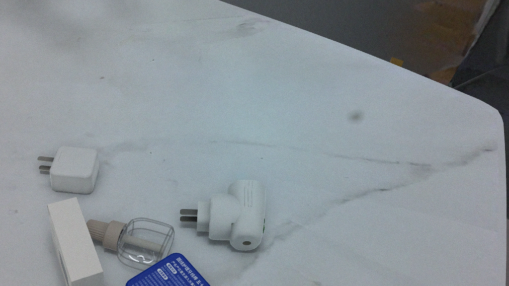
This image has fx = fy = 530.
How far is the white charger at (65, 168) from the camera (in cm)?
52.1
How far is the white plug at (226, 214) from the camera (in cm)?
48.5
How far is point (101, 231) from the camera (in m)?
0.461
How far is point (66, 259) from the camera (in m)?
0.399
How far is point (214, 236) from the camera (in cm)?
47.9
